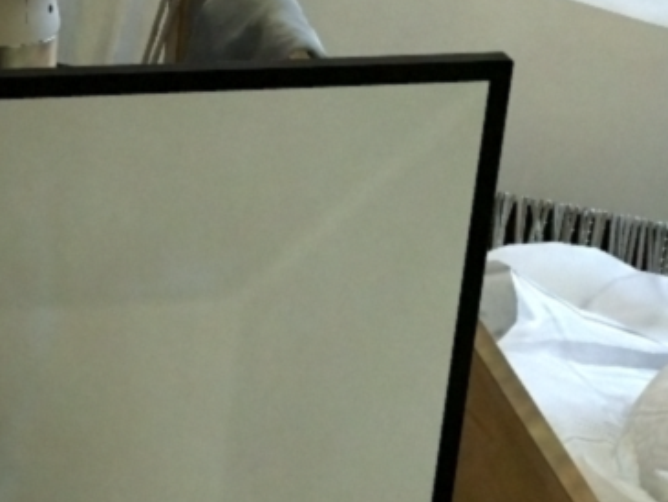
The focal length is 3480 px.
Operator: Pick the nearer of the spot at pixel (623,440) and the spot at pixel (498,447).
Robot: the spot at pixel (498,447)
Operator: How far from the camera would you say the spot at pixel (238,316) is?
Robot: 1.6 meters
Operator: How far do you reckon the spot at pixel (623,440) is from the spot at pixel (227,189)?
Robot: 1.3 meters
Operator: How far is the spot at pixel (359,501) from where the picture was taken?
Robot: 1.7 meters
